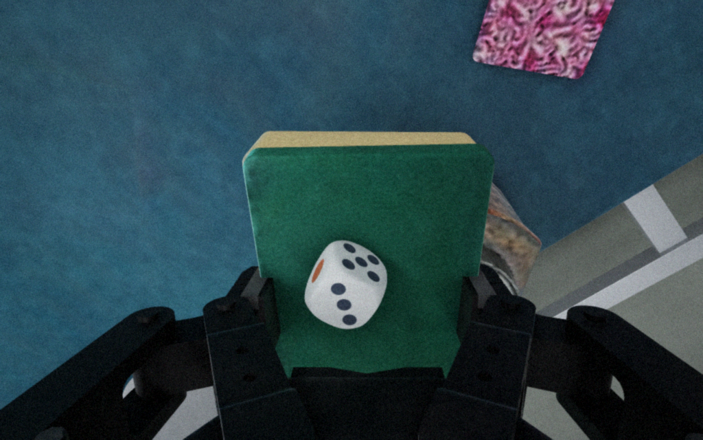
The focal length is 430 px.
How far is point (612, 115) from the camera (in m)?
0.231
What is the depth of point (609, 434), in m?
0.094
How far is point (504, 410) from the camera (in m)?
0.064
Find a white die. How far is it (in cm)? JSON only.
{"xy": [351, 280], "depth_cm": 11.0}
